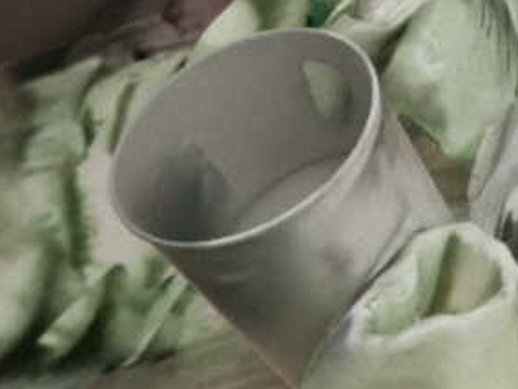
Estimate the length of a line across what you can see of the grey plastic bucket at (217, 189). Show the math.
Physical size ~ 44.5 cm
Edges: (189, 282), (379, 86)
Apparent size = sqrt((379 - 189)**2 + (282 - 86)**2) = 273 px
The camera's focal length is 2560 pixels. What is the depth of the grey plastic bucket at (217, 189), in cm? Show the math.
Depth = focal length * physical size / apparent size = 2560 * 44.5 / 273 = 417.3 cm
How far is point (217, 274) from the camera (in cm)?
411.0
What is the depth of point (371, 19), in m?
4.477
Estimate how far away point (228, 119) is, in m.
4.453
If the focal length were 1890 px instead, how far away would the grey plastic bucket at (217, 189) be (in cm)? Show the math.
Depth = focal length * physical size / apparent size = 1890 * 44.5 / 273 = 308.1 cm
